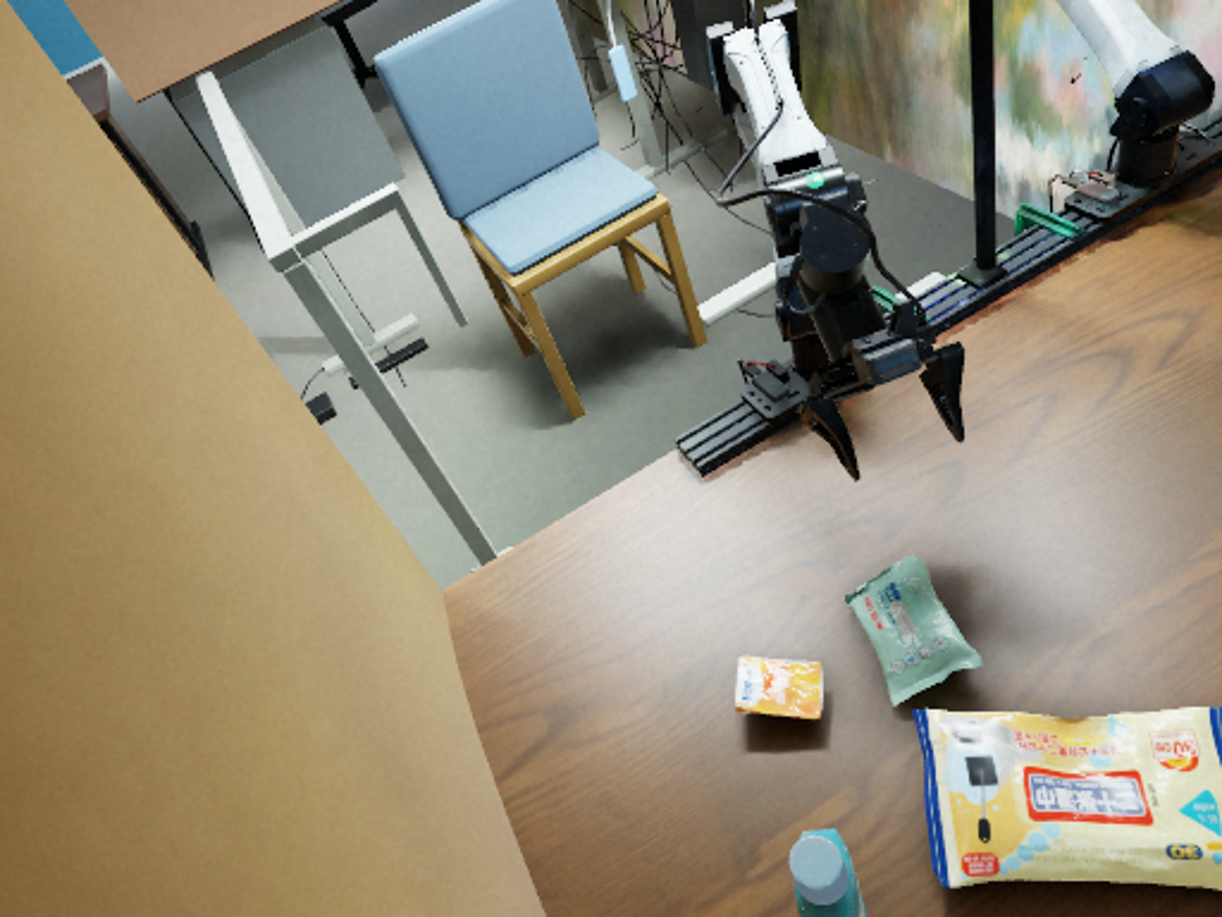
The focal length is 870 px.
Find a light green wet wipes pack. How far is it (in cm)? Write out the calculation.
Pixel: (896, 607)
Edge pixels: (871, 644), (944, 610)
Apparent size = √((944 - 871)² + (644 - 610)²) = 81 px
Real size ≈ 7.1 cm
Distance from the camera = focal length × real size / apparent size = 870 × 7.1 / 81 = 76.3 cm
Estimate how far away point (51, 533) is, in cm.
31.2
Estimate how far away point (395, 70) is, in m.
1.93
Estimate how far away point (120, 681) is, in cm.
30.2
